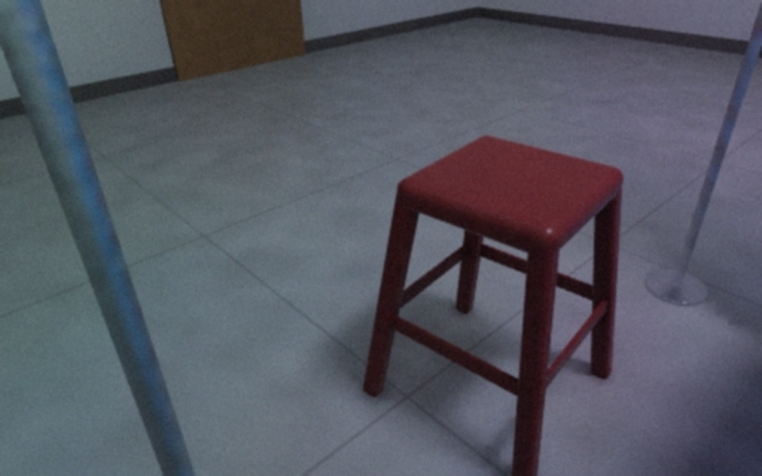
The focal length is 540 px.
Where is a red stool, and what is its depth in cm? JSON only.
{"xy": [560, 204], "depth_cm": 75.7}
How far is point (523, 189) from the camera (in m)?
0.799
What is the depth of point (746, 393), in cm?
104.8
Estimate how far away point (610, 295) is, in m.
0.970
